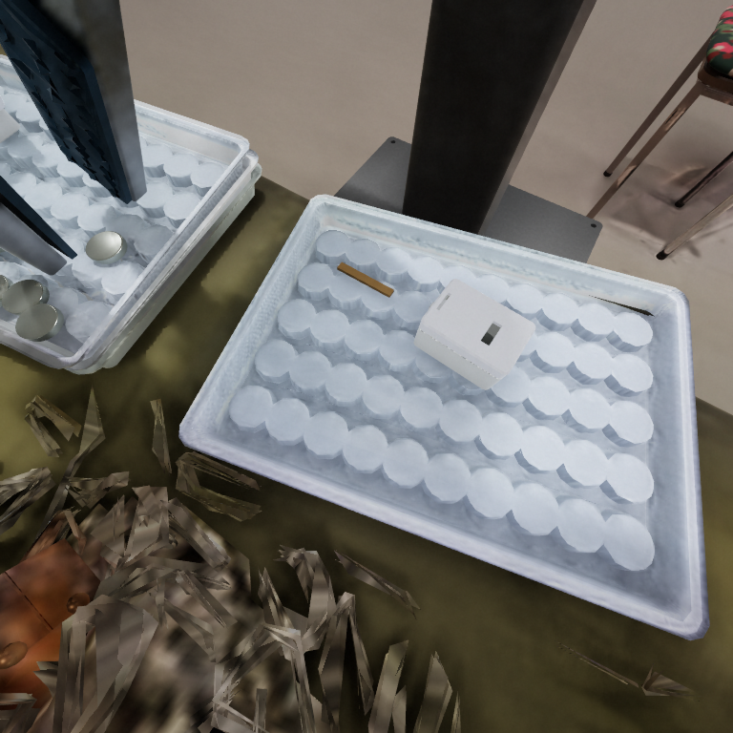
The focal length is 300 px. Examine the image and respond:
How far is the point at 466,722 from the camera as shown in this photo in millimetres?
67

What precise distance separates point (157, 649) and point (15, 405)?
8.6cm

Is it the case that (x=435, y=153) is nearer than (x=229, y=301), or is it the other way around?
(x=229, y=301)

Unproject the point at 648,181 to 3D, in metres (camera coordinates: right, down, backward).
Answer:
(1.069, -0.700, -1.153)

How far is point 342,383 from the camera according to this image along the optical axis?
0.090 metres

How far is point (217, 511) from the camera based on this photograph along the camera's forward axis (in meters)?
0.080

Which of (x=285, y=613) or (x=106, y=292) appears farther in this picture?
(x=106, y=292)

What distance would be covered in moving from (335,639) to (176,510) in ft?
0.155

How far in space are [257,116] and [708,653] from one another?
1717 millimetres

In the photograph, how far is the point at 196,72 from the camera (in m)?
1.384

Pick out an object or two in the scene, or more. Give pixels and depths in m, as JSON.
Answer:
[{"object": "white plastic case", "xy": [468, 314], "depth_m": 0.083}, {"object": "stool", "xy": [716, 72], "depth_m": 0.678}, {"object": "small brown stick", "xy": [386, 291], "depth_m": 0.100}, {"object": "silver button battery", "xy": [111, 250], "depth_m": 0.095}, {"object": "white tray", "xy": [596, 491], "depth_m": 0.084}]

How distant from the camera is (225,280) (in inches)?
4.30

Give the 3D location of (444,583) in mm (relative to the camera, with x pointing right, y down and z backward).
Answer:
(19, 54, -76)

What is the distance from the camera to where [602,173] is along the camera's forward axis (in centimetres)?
116.8

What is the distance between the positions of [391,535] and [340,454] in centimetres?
2.5

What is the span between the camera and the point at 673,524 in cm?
7.6

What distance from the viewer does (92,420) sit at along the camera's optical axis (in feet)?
0.272

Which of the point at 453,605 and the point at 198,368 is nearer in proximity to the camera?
the point at 453,605
